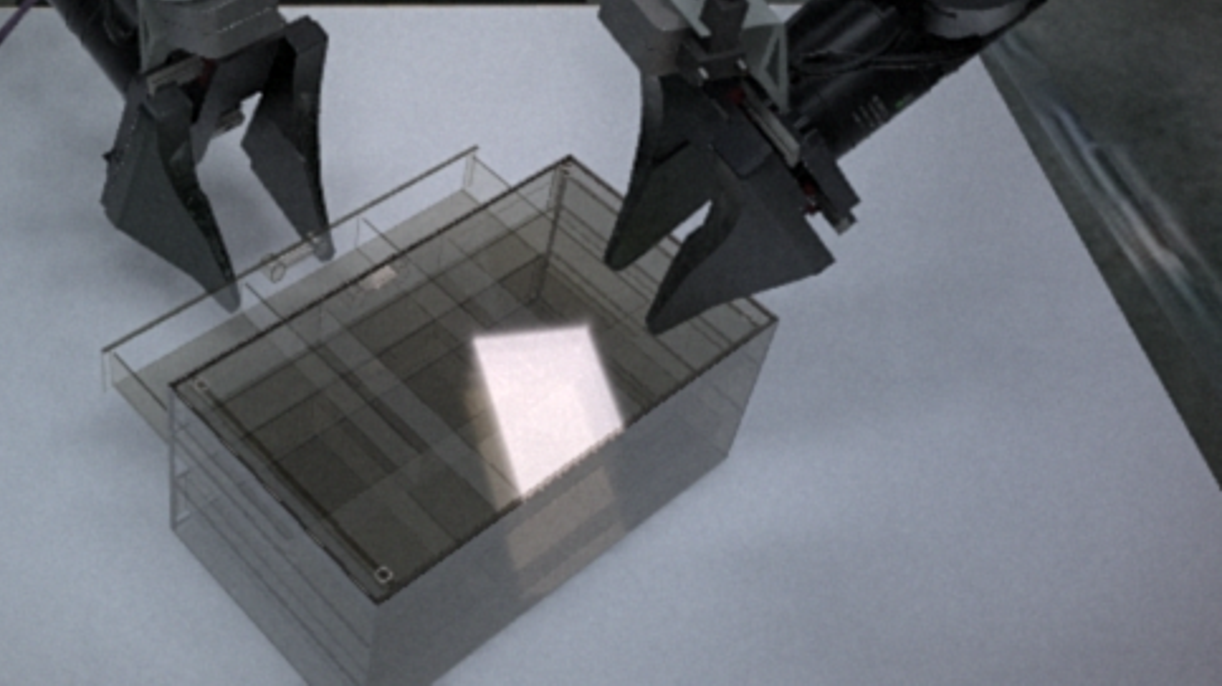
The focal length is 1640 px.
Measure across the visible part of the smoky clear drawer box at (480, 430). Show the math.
Actual size ≈ 20.5 cm
Endpoints: (325, 228), (584, 566)
Size in the image = √((584 - 325)² + (566 - 228)²) = 426 px
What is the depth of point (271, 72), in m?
0.805
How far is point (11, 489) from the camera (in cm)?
75.1
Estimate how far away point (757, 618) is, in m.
0.740
